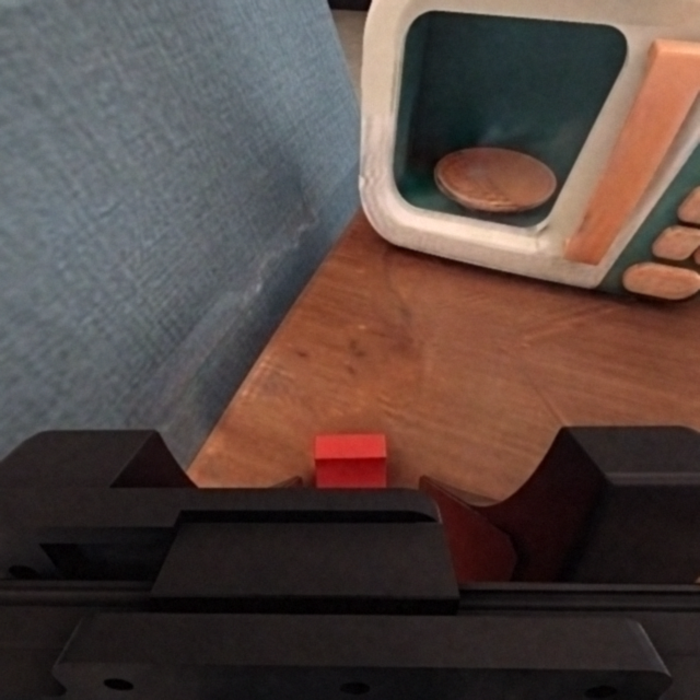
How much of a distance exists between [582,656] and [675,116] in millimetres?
195

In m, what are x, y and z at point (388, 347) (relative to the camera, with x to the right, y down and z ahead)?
(0.023, -0.002, 0.210)

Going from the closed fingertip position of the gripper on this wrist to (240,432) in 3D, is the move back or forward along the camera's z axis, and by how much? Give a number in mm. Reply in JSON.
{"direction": "forward", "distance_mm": 22}

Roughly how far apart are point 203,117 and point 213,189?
45 mm

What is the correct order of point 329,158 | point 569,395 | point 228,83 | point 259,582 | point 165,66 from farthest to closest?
point 329,158, point 228,83, point 165,66, point 569,395, point 259,582

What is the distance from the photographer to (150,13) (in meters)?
0.207

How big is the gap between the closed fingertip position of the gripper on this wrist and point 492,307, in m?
0.139

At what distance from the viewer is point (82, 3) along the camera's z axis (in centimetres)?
17.6

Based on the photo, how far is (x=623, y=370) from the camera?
197 mm

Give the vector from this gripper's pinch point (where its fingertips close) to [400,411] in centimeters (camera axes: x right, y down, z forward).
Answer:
(2.1, -2.7, 2.7)

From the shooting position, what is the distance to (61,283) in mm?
171

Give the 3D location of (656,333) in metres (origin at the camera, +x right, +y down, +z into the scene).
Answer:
(0.180, -0.010, 0.211)

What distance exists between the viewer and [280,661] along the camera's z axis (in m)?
0.028

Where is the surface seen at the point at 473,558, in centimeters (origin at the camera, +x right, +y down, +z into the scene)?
(3.0, 5.1, 8.9)

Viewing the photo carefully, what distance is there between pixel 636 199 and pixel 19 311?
281mm

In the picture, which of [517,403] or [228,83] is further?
[228,83]

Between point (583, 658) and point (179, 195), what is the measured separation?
265 mm

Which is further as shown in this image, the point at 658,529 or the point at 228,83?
the point at 228,83

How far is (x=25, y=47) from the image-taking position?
15.7cm

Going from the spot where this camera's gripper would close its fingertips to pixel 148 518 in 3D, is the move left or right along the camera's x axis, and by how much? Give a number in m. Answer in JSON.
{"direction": "left", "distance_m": 0.027}

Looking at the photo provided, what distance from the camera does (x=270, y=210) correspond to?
1.005 feet

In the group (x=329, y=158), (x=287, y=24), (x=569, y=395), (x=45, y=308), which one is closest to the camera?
(x=45, y=308)

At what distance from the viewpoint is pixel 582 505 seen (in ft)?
0.158

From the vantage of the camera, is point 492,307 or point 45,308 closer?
point 45,308

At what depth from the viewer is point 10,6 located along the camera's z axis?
152 millimetres

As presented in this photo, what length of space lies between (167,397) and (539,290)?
0.816 ft

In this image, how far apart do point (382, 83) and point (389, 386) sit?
0.497 feet
